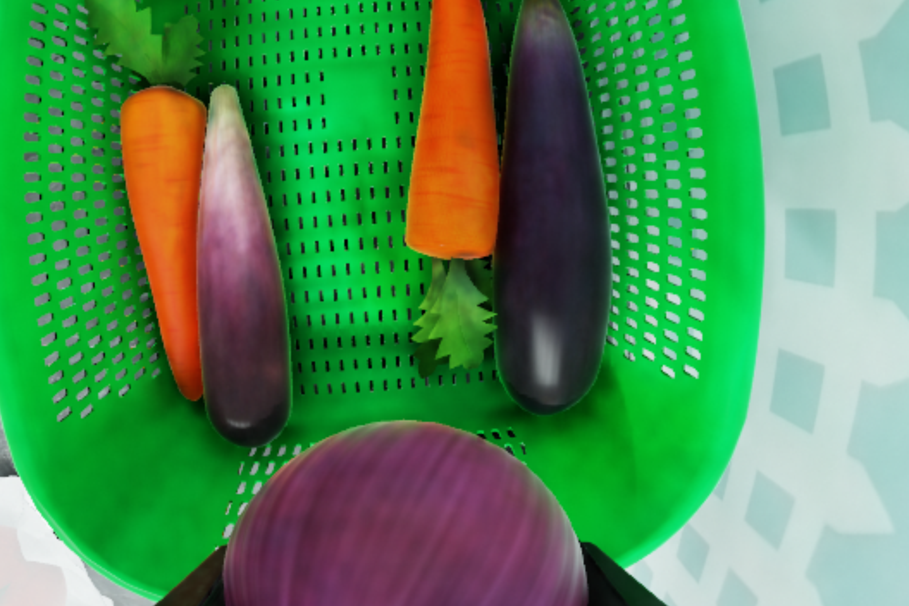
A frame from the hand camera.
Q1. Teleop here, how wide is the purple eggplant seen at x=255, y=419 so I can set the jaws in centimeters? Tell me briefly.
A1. Approximately 3 centimetres.

